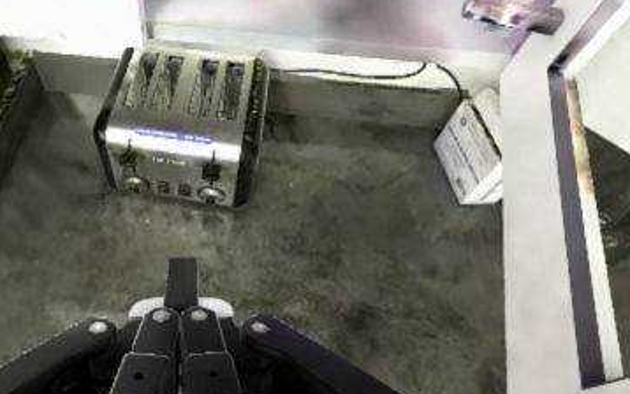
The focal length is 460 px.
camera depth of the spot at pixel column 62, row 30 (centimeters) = 38.8
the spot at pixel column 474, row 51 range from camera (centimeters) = 47.1
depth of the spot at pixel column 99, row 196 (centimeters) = 81.5
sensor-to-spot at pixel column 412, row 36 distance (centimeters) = 46.8
